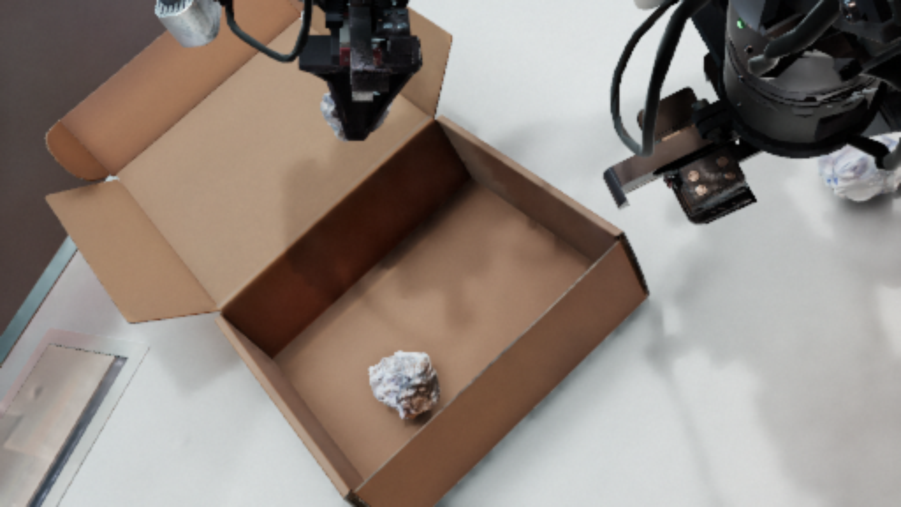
The width of the crumpled paper ball at (405, 386) is 4 centimetres.
The camera is separated from the flat rectangular panel by 69 centimetres.
Taking depth into account, the flat rectangular panel at (23, 444) and the crumpled paper ball at (405, 386) are 34 centimetres apart.
The crumpled paper ball at (405, 386) sits 54 centimetres from the camera.
